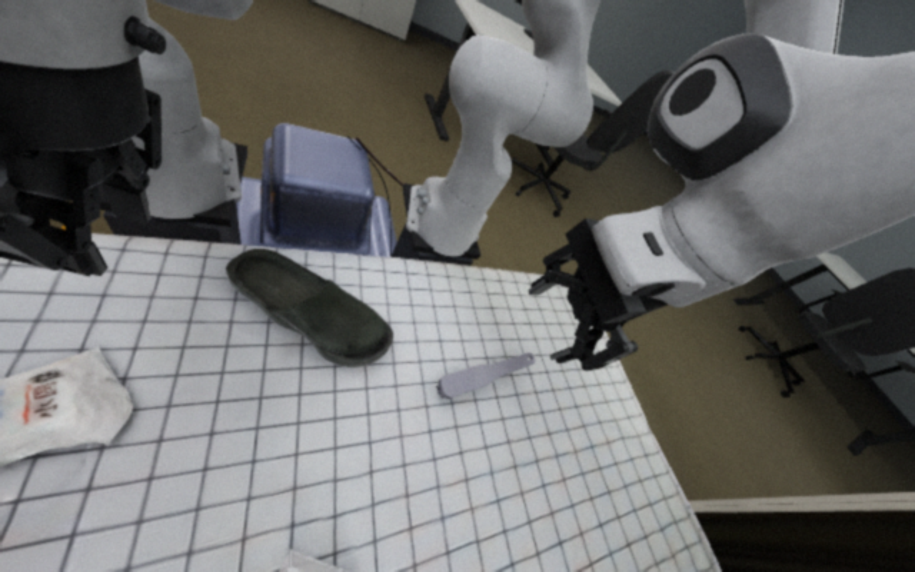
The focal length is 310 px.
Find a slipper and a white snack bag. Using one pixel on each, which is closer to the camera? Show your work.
Slipper: pixel (369, 338), depth ~ 49.2 cm
White snack bag: pixel (29, 399), depth ~ 31.0 cm
Compare the depths: 31.0 < 49.2
Closer to the camera: white snack bag
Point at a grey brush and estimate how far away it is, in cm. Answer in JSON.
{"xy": [458, 381], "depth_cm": 52.4}
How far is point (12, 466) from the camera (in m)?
0.309
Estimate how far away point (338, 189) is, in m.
0.667
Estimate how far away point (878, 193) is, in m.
0.172
